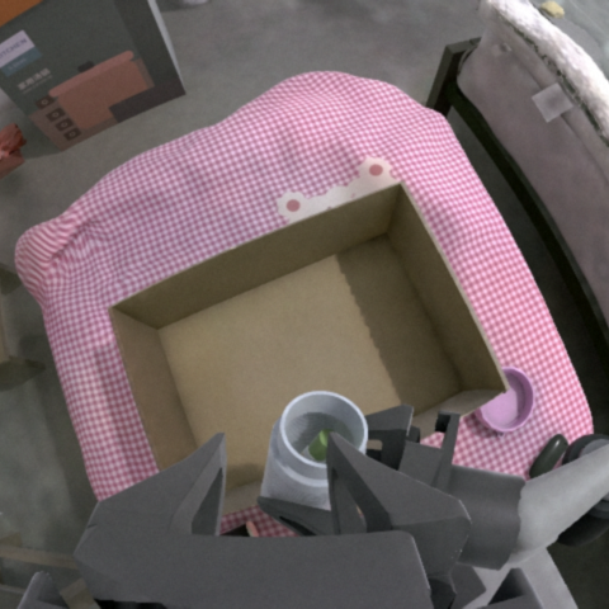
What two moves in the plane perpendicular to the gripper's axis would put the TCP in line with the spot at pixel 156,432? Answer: Left by 4.0 in / down by 4.2 in.
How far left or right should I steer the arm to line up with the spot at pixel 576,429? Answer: Right by 13.7 in.
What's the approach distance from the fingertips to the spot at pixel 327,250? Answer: 11.8 in.
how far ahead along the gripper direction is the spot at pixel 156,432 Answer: 6.0 in.
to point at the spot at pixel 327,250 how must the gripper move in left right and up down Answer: Right by 2.3 in / up by 0.8 in.
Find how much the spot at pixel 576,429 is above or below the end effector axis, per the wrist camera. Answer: Down by 5.9 in.
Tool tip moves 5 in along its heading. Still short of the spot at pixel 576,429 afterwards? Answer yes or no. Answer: Yes.
